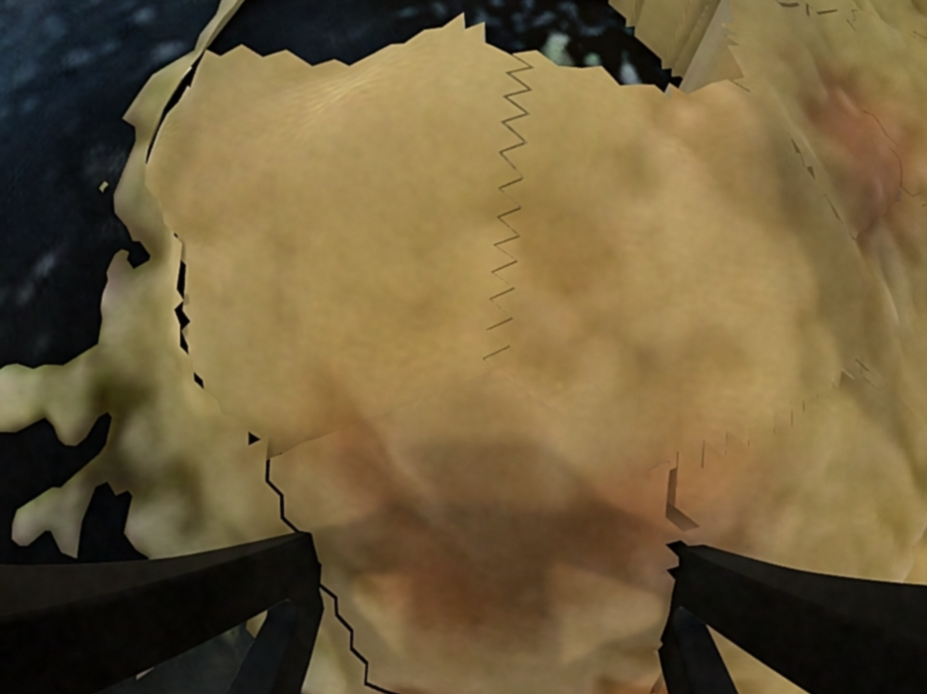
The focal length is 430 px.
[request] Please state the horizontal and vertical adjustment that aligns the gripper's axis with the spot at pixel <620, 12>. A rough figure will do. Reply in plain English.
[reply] The in-plane displacement between the gripper axis and the spot at pixel <620, 12> amounts to 4 centimeters right and 15 centimeters up.
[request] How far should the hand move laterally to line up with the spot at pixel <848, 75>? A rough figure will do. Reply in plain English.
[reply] The off-center distance of the spot at pixel <848, 75> from the gripper centerline is 11 centimeters right.
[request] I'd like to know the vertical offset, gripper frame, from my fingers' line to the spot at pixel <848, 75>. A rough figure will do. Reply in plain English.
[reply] In the end effector frame, the vertical misalignment between the approach axis and the spot at pixel <848, 75> is 12 centimeters up.
